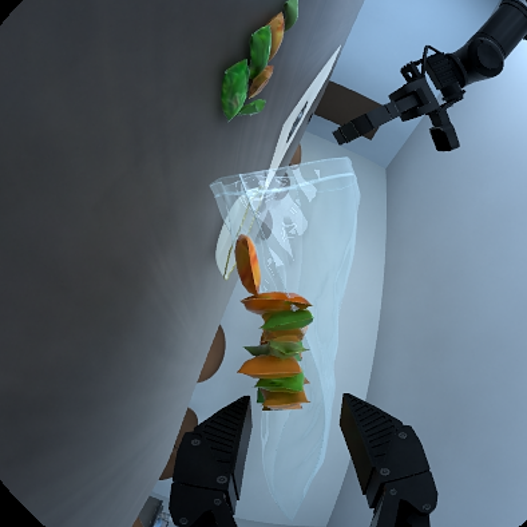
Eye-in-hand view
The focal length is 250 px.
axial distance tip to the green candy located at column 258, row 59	6mm.
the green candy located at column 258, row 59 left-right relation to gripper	Left.
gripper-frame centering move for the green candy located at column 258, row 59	Left 27mm and up 245mm.
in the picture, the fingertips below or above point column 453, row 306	Below.
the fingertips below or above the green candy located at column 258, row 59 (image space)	Below.
